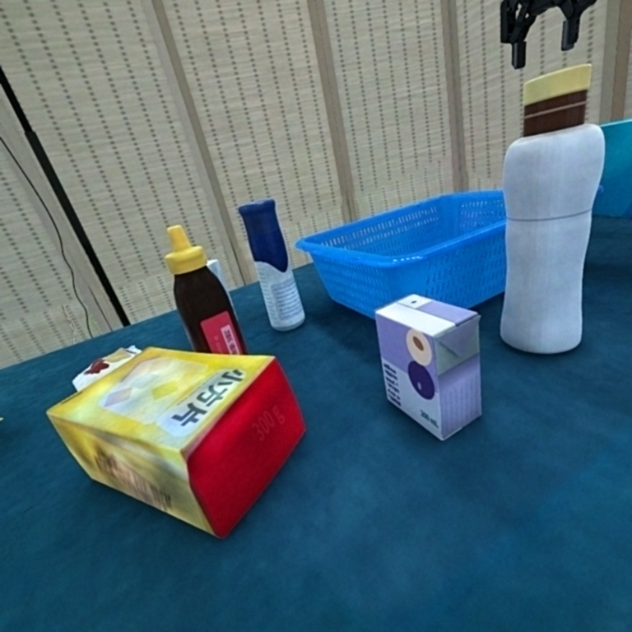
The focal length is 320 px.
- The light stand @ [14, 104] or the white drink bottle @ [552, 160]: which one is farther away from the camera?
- The light stand
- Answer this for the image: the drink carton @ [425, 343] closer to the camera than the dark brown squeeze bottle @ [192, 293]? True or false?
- True
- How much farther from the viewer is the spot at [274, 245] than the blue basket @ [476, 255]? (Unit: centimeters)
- Approx. 6.2 cm
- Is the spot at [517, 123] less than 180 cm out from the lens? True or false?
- True
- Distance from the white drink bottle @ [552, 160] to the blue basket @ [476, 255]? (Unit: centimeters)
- Approx. 13.3 cm
